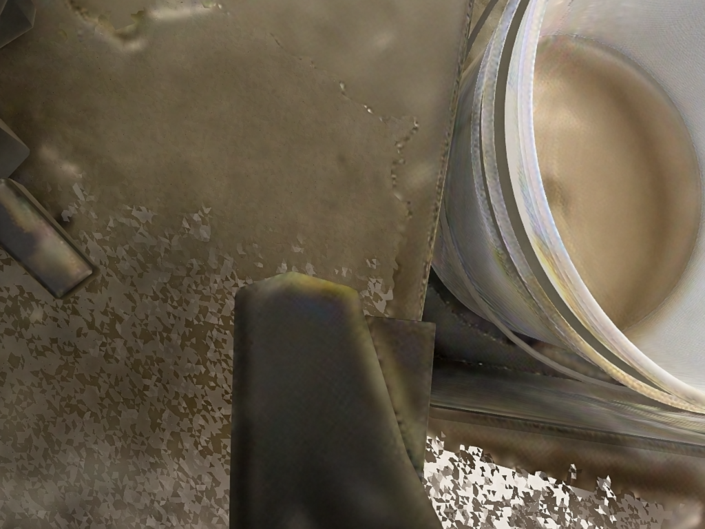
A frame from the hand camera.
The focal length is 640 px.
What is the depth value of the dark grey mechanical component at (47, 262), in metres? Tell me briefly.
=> Estimated at 0.139 m.
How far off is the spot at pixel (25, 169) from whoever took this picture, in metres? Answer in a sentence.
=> The depth is 0.178 m.
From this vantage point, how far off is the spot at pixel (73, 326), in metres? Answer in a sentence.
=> I'd say 0.179 m.
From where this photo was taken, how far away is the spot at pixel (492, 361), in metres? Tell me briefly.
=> Depth: 0.369 m.
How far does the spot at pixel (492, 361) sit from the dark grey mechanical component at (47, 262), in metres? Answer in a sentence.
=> The distance is about 0.279 m.
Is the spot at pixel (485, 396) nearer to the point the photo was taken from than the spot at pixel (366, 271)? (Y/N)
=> N
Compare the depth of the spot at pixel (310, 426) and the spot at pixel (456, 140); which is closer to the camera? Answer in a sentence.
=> The spot at pixel (310, 426) is the nearer one.
